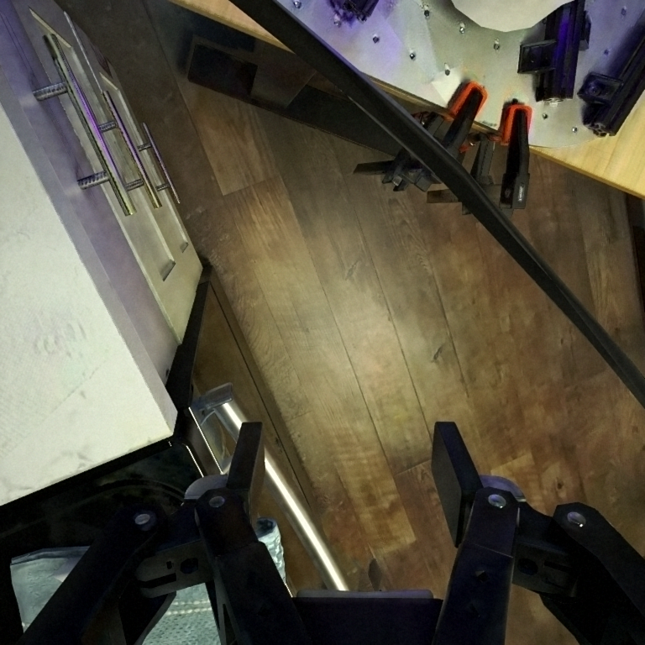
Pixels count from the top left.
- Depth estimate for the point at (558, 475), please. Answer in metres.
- 1.62 m
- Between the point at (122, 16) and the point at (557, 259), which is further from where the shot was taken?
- the point at (557, 259)
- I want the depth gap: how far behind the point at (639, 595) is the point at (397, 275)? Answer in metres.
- 1.23 m
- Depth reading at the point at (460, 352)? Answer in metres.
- 1.43 m
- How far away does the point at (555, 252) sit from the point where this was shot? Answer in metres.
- 1.40 m
